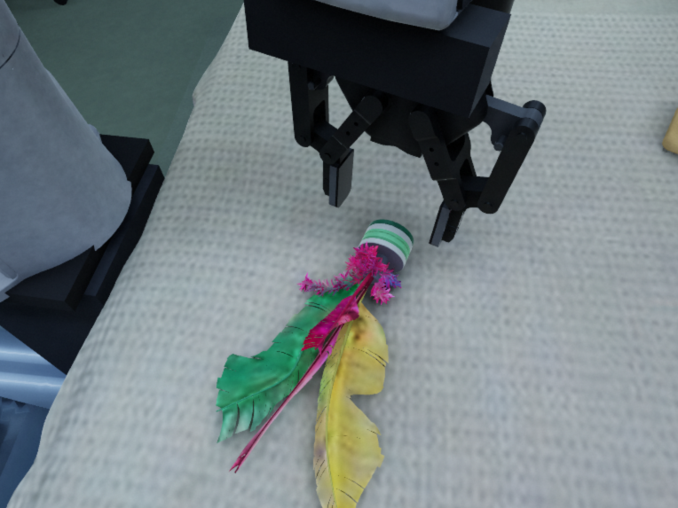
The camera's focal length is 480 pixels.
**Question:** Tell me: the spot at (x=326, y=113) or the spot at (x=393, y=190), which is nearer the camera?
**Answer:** the spot at (x=326, y=113)

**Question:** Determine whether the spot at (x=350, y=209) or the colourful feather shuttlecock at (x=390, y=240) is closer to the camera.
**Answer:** the colourful feather shuttlecock at (x=390, y=240)

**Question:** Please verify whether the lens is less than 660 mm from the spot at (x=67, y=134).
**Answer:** yep

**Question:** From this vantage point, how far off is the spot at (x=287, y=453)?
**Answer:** 298 mm

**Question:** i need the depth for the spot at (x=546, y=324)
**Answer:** 349 mm

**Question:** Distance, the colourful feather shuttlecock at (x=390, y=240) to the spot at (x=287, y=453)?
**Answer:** 158 mm

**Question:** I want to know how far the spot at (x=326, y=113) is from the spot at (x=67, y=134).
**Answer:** 183 mm

